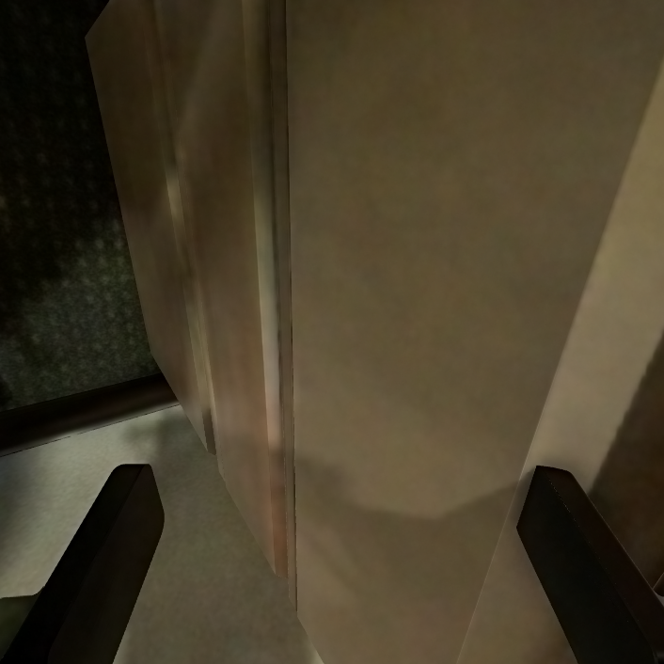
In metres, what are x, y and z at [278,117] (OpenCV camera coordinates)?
(-0.019, -0.077, 0.139)

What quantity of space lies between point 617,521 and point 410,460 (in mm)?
52

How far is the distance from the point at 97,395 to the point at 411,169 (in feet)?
2.25

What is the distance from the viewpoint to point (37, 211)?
0.50 m

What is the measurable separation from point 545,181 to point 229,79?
0.14m

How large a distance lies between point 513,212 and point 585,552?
0.209ft

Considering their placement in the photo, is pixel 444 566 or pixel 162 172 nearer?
pixel 444 566

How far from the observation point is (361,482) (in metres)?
0.15

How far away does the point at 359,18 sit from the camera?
3.78 inches

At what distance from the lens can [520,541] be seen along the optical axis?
9.7 centimetres

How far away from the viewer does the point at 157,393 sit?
2.114ft

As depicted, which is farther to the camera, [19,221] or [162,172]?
[19,221]

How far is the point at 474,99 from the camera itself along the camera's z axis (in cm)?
7.8

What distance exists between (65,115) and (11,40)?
0.08m

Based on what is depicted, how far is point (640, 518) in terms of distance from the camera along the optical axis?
0.272 feet

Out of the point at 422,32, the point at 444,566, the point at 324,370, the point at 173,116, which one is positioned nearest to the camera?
the point at 422,32

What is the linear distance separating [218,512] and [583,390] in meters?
0.46

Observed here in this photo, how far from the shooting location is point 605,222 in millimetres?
65

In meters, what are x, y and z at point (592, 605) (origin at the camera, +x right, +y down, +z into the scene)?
(0.045, 0.048, 0.069)

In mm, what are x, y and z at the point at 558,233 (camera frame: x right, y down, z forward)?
(41, -18, 71)

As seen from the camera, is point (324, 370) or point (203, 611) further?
point (203, 611)

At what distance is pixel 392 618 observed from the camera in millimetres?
156

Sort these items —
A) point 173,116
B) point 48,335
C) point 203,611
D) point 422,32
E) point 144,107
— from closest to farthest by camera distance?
point 422,32 < point 173,116 < point 144,107 < point 203,611 < point 48,335
